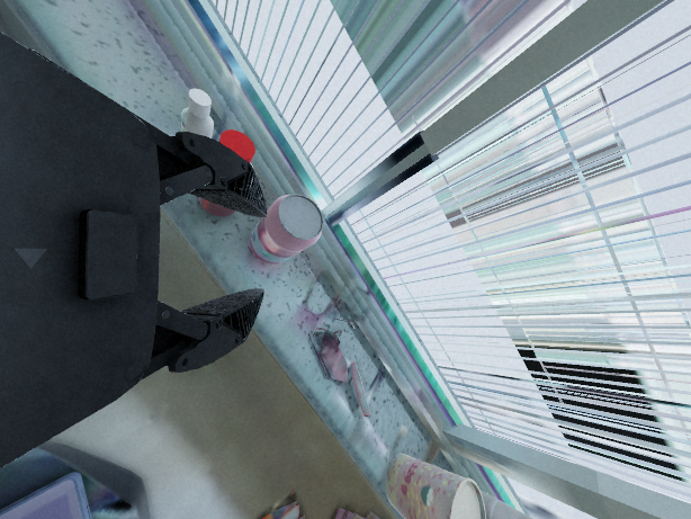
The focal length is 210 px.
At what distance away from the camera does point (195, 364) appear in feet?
0.337

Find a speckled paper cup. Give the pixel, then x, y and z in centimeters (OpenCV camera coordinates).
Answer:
[432,493], at (11.2, 31.4, 29.4)

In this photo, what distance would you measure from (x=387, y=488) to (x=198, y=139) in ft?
1.641

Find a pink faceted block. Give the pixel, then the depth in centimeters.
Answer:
[340, 366], 33.6 centimeters

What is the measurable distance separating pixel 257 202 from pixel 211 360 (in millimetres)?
106

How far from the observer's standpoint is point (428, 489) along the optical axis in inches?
11.86

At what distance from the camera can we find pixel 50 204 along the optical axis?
0.141ft

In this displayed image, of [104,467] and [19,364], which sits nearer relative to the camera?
[19,364]

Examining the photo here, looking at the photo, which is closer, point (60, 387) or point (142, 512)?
point (60, 387)

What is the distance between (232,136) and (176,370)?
0.651 feet

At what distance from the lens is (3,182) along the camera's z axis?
1.47 inches

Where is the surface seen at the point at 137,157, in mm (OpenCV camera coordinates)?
(-60, -29, 59)

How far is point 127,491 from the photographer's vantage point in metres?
0.269

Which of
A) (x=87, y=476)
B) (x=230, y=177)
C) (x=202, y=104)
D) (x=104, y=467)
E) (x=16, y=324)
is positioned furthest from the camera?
(x=104, y=467)

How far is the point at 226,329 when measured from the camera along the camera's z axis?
0.125 meters

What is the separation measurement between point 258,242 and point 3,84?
0.787ft

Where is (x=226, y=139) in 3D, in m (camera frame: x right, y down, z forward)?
(-0.113, -0.112, 0.194)

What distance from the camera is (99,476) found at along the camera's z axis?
0.847 feet

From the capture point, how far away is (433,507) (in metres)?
0.283
